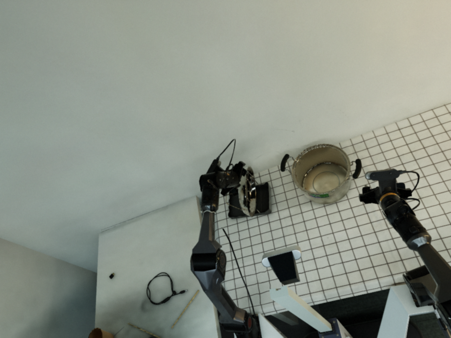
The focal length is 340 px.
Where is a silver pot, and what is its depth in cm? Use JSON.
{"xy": [332, 163], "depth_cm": 146.0}
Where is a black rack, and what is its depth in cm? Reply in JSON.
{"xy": [265, 203], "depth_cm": 149.9}
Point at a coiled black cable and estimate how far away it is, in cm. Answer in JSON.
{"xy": [168, 298], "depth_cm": 145.8}
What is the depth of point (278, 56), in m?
1.089
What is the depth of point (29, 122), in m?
1.172
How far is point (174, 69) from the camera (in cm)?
107.6
